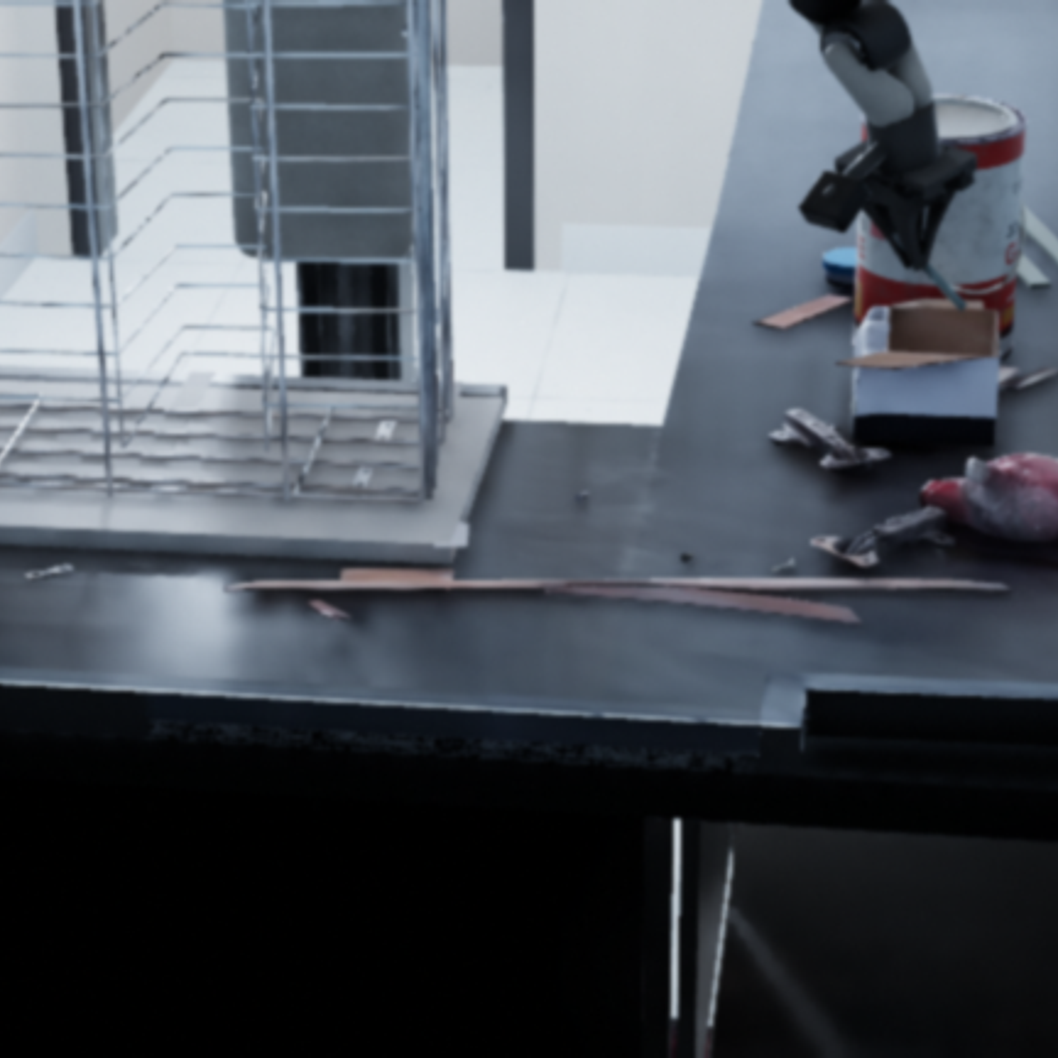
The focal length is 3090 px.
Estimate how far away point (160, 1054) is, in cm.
231.1
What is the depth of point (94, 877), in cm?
225.6
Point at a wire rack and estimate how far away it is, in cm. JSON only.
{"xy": [77, 437], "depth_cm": 264.9}
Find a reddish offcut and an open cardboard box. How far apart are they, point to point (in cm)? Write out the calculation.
Reddish offcut: at (841, 613), depth ≈ 232.7 cm
Open cardboard box: at (907, 388), depth ≈ 260.4 cm
Offset in the image plane ≈ 20.9 cm
Depth offset = 260.4 - 232.7 = 27.7 cm
Distance = √(offset in the image plane² + depth offset²) = √(20.9² + 27.7²) = 34.7 cm
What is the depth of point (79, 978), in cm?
229.6
